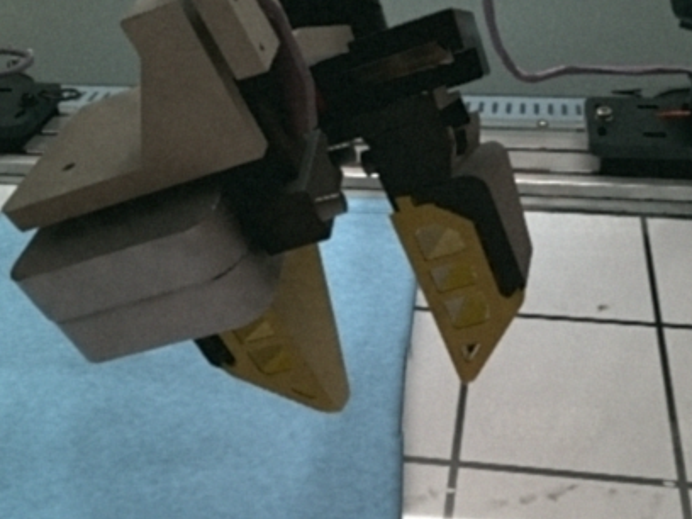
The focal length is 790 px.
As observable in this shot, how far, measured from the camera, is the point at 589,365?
0.40 metres

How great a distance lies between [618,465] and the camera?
1.147 feet

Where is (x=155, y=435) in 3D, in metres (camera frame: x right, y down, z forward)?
(-0.087, 0.081, 0.386)

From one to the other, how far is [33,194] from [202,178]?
0.102 ft

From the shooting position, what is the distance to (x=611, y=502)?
0.34m

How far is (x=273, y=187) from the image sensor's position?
141mm

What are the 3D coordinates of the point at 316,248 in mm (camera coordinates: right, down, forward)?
(-9, -4, 257)

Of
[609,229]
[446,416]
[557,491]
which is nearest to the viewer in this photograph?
[557,491]

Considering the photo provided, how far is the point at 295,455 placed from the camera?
36.8 cm

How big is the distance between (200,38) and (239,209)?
0.03m

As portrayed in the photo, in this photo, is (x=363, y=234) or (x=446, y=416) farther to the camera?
(x=363, y=234)

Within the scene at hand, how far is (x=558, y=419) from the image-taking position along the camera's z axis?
0.37 meters

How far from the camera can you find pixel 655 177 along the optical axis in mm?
526

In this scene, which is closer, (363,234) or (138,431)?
(138,431)

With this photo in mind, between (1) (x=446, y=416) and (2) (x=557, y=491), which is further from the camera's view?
(1) (x=446, y=416)

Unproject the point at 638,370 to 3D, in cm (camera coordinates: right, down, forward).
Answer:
(14.7, 5.6, 39.1)

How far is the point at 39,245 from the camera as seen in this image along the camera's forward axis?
150 mm

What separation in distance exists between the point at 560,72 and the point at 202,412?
14.53 inches

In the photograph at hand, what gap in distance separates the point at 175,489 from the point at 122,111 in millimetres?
237

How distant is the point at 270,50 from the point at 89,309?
5.6 centimetres

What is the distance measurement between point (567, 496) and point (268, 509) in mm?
128

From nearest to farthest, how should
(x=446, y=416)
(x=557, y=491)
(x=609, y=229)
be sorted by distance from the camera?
(x=557, y=491) < (x=446, y=416) < (x=609, y=229)

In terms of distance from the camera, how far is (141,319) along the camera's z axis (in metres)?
0.15
